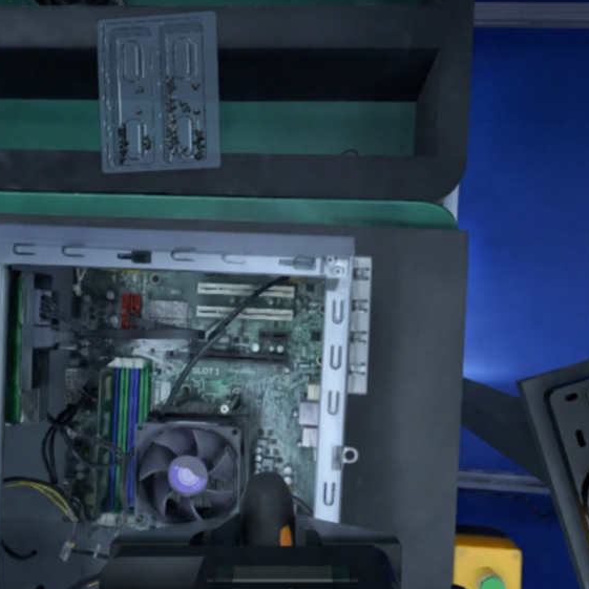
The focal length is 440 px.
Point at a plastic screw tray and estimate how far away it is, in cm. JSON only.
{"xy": [140, 39], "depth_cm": 42.3}
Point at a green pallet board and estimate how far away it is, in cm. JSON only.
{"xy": [234, 206], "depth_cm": 42.4}
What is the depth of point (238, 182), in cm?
42.1
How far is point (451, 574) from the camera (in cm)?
40.6
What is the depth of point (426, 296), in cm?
40.4
